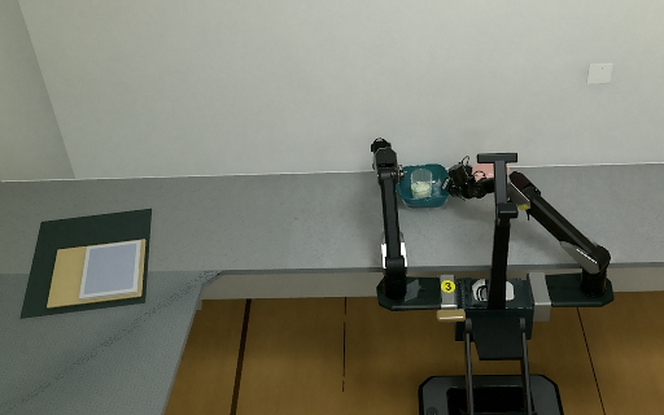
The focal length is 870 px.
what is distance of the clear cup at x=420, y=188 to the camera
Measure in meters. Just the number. 3.29
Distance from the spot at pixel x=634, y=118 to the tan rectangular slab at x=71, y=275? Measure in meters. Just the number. 2.18
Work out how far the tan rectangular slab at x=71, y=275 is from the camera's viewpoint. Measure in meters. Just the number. 3.14
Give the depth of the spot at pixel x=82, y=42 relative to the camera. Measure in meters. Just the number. 3.18
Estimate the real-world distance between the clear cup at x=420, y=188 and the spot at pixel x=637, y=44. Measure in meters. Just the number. 0.93
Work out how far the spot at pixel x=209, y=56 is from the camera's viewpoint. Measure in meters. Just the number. 3.20
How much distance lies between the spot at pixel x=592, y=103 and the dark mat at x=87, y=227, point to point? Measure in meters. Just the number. 1.99
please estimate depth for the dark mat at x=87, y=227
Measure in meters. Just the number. 3.36
